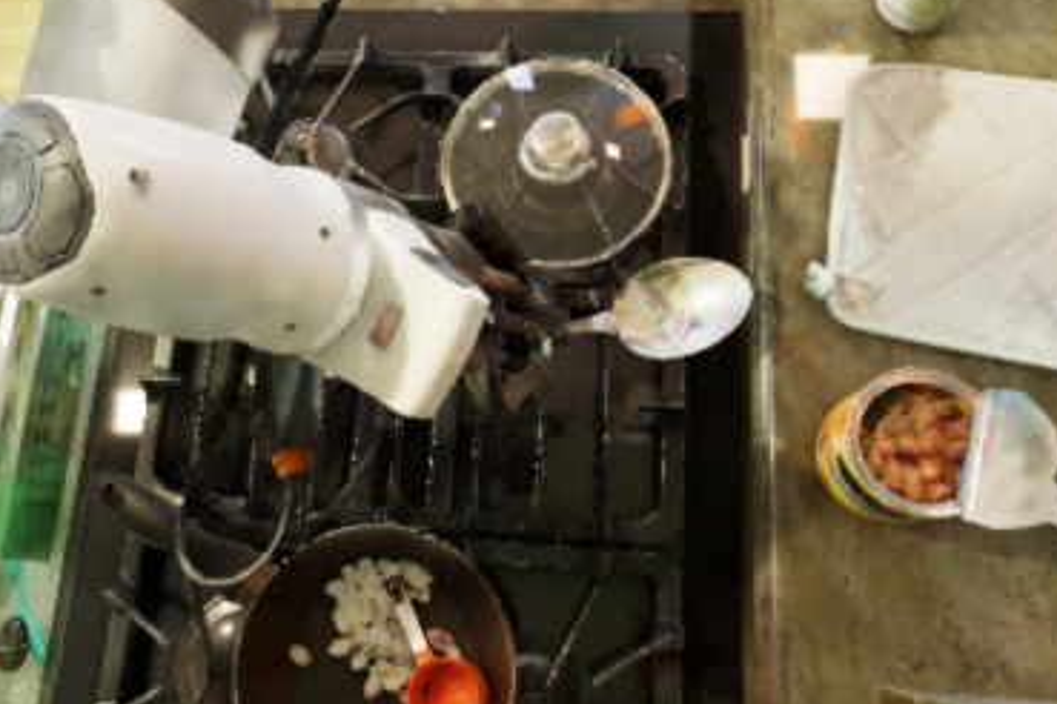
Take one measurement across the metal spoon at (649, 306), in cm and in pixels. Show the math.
Real span ≈ 6.4 cm
Endpoints: (633, 277), (679, 357)
Span in pixels = sqrt((679 - 633)^2 + (357 - 277)^2) = 92 px
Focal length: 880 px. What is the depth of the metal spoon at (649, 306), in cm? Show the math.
Depth = focal length * real span / span in pixels = 880 * 6.4 / 92 = 61.2 cm
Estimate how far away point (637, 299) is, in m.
0.594
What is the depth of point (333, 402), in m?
0.774
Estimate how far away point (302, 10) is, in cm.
88.2
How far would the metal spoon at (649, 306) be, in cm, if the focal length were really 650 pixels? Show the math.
Depth = focal length * real span / span in pixels = 650 * 6.4 / 92 = 45.2 cm
